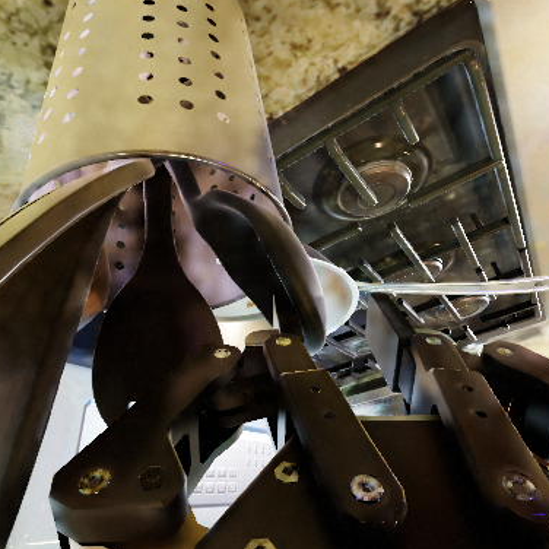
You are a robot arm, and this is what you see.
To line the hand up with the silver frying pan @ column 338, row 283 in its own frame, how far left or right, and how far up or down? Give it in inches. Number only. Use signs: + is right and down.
(2.7, 4.1)

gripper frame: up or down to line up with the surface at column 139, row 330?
down

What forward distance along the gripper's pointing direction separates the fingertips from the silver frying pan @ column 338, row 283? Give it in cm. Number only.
30.6

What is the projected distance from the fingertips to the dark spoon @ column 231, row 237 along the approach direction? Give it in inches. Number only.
1.8

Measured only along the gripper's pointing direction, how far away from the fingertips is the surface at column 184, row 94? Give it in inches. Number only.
0.9

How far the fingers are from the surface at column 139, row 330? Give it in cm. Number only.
9.8

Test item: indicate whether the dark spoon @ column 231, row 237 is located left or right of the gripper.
left

